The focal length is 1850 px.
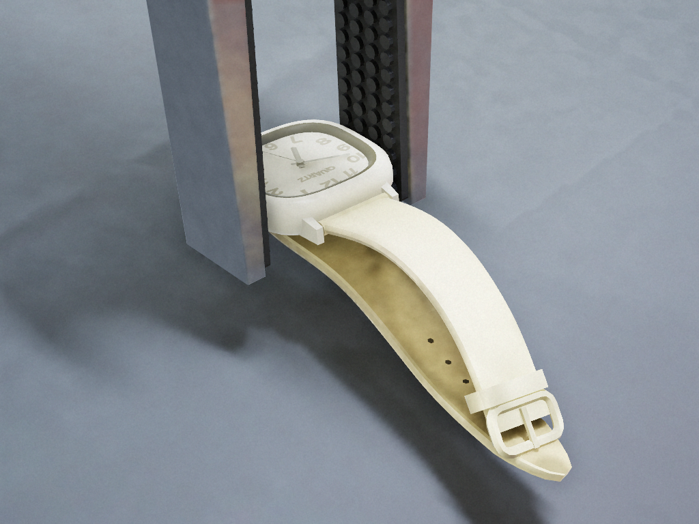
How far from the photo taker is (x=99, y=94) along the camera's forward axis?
45.9cm

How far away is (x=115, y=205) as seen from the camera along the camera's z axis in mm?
427

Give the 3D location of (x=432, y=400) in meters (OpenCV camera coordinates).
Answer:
(0.017, 0.029, 0.386)

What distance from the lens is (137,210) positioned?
0.426 metres

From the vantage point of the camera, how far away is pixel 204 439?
1.223 ft

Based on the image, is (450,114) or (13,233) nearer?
(13,233)

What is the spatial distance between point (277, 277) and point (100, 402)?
0.179ft

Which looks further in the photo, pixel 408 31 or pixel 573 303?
pixel 573 303

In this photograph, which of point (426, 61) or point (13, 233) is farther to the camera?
point (13, 233)

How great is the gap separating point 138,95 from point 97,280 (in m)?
0.070

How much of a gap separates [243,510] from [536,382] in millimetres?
62

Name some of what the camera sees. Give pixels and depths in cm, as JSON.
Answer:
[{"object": "cream wristwatch", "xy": [456, 348], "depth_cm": 37.2}]

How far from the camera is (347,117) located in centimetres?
40.2

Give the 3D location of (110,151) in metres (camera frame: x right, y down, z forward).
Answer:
(-0.057, -0.026, 0.442)

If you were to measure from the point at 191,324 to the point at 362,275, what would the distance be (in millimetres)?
42

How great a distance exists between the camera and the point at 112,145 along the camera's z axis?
0.444 meters

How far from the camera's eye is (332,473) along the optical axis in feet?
1.209

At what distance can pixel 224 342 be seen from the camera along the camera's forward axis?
0.395 metres
